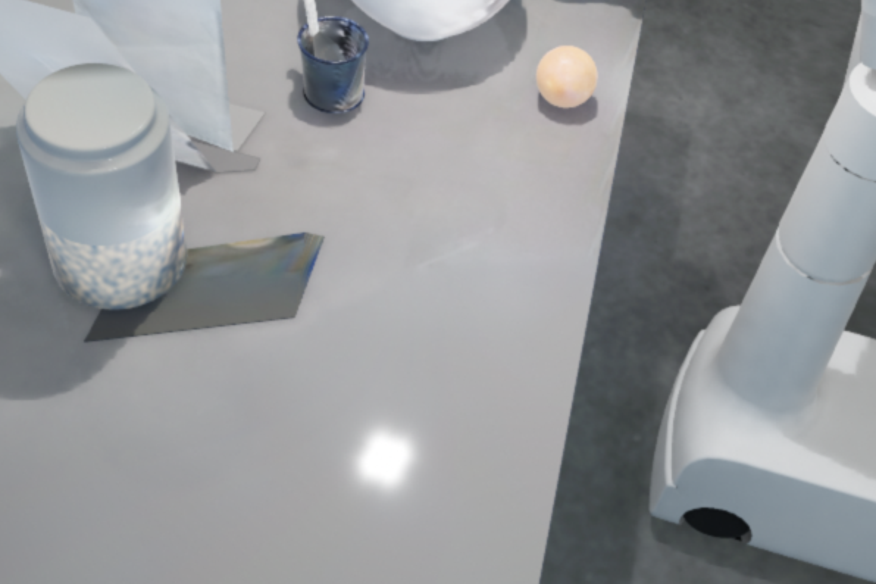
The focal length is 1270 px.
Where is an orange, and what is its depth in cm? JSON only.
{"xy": [571, 88], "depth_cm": 175.2}
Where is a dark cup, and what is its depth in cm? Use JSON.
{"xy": [329, 94], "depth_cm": 172.8}
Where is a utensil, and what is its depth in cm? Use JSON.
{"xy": [324, 43], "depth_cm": 174.1}
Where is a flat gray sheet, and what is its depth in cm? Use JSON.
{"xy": [249, 287], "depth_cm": 155.4}
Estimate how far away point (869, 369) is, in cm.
229.4
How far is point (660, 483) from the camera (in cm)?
228.9
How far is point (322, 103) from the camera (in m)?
1.745
